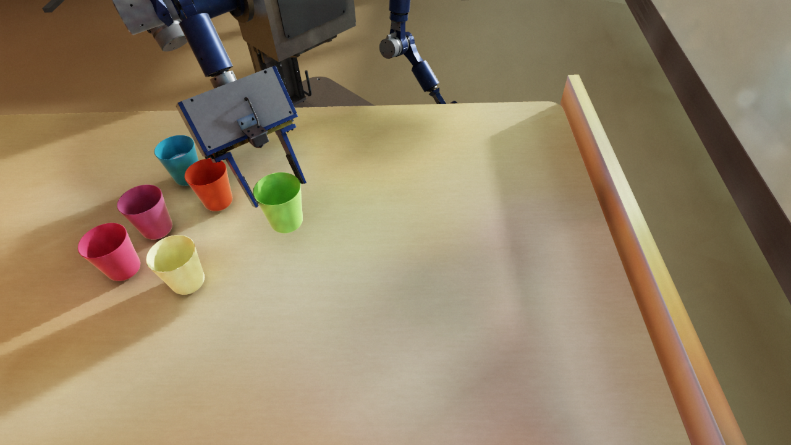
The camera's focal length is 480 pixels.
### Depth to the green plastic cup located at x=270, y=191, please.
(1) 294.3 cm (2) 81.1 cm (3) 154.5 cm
2

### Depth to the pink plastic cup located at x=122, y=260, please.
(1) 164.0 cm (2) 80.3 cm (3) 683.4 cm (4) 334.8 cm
2

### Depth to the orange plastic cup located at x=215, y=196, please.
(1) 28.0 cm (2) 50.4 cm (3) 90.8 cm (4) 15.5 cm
3

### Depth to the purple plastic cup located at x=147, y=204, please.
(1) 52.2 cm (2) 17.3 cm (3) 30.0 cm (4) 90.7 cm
4

